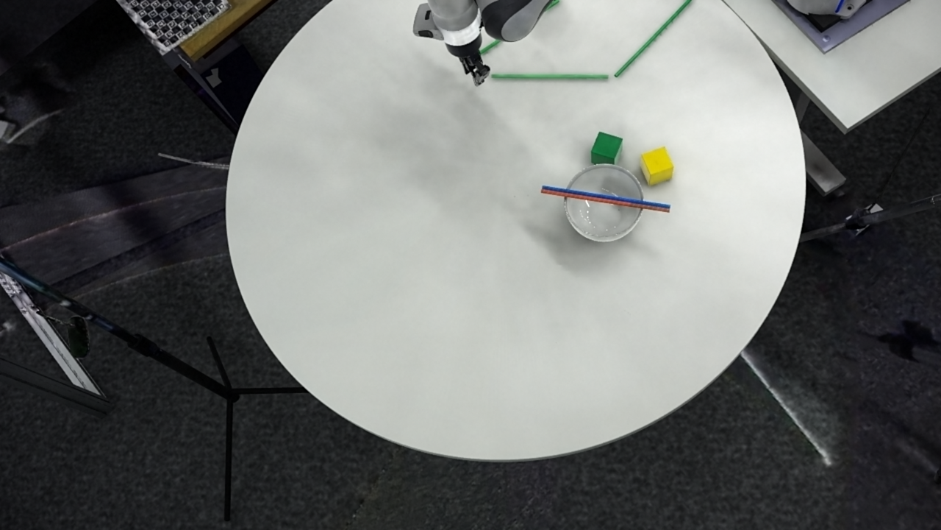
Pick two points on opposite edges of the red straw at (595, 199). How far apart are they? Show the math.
Real span ≈ 24.5 cm
Endpoints: (541, 191), (669, 210)
Apparent span = √((669 - 541)² + (210 - 191)²) = 129 px
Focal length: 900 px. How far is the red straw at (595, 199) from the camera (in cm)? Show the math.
Depth = focal length × real span / apparent span = 900 × 24.5 / 129 = 170.9 cm
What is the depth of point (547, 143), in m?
1.863
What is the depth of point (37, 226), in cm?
283.0
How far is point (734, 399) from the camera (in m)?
2.350
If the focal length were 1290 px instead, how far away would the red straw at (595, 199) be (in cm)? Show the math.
Depth = focal length × real span / apparent span = 1290 × 24.5 / 129 = 245.0 cm
